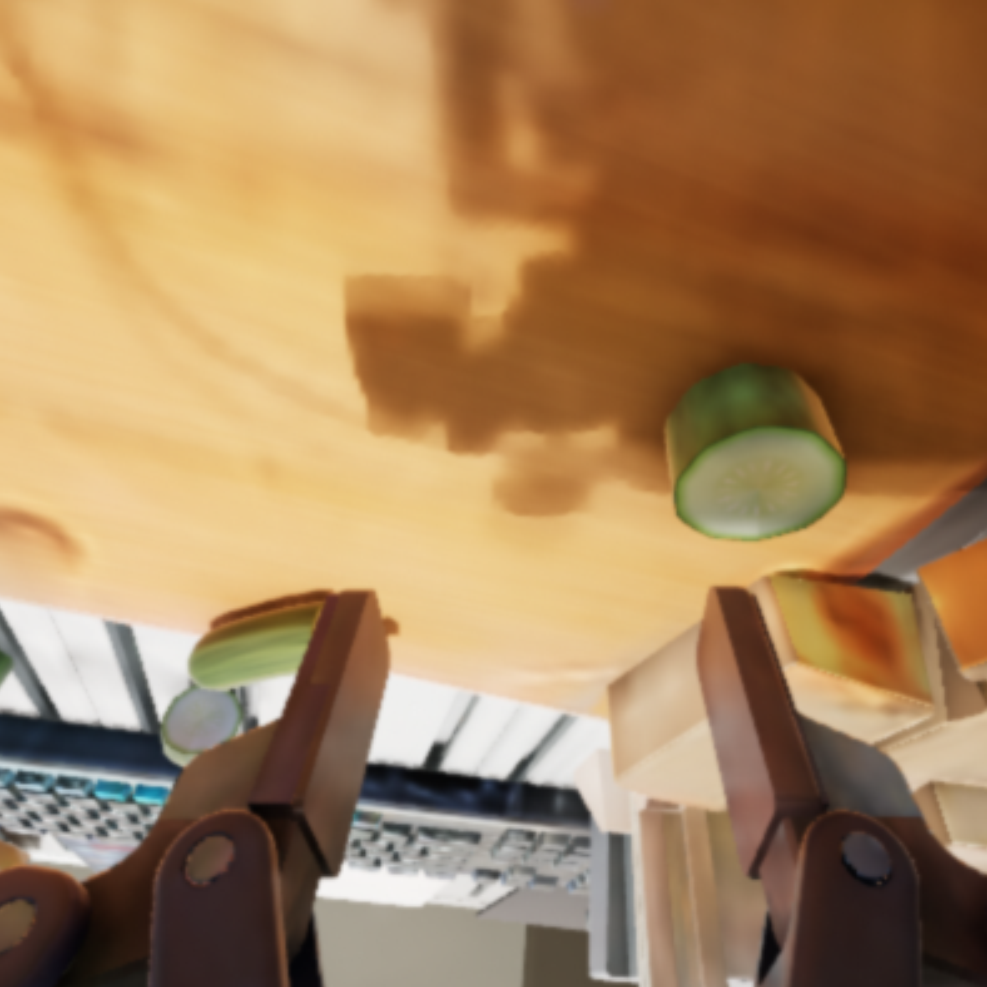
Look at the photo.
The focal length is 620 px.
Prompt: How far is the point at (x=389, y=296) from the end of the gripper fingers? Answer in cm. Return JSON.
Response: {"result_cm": 6.8}

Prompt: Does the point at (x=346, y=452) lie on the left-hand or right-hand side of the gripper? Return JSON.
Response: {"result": "left"}

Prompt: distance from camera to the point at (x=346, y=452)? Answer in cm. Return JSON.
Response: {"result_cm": 15.7}

